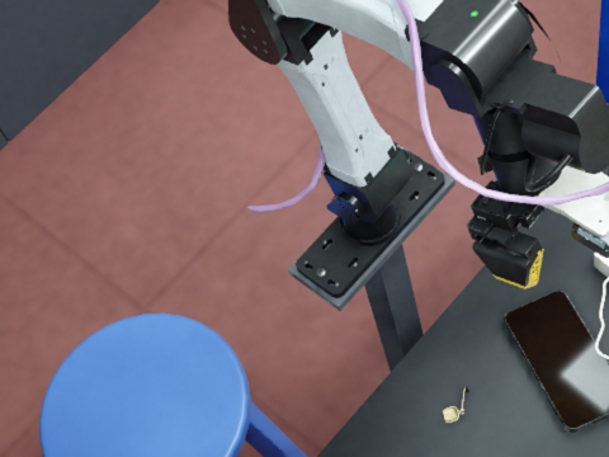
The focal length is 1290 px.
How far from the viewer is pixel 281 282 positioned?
7.765ft

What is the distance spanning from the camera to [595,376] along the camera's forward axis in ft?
4.468

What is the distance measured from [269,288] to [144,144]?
43.8 centimetres

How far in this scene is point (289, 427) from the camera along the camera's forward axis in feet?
7.284

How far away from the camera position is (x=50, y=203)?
2550mm

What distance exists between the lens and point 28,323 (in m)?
2.420

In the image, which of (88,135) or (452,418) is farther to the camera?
(88,135)

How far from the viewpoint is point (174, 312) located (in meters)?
2.375

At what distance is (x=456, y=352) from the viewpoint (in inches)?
55.79

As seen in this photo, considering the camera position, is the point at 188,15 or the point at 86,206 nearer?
the point at 86,206

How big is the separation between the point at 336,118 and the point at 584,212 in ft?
1.013

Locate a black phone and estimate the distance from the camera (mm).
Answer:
(570, 380), 1365 mm

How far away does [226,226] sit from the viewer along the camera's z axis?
2449 millimetres

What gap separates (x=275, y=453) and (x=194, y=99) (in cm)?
93.9

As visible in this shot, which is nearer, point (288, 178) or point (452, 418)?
point (452, 418)

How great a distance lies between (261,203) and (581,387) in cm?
118.4

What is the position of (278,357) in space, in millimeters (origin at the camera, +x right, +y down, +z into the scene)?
(-46, 229, 2291)

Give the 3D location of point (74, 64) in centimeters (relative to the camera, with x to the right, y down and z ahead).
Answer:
(-47.4, -33.9, 266.3)
